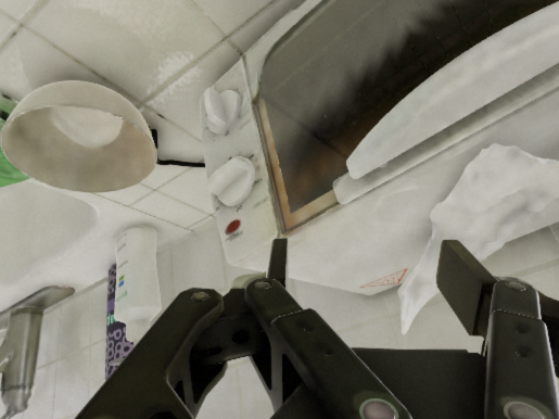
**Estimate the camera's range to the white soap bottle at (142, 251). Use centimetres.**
57.7 cm

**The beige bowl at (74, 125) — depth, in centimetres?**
39.5 cm

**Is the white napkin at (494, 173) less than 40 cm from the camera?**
yes

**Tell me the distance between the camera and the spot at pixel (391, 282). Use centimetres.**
40.4 cm

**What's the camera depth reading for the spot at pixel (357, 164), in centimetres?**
20.4 cm

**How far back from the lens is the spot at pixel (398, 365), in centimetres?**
8.6 cm

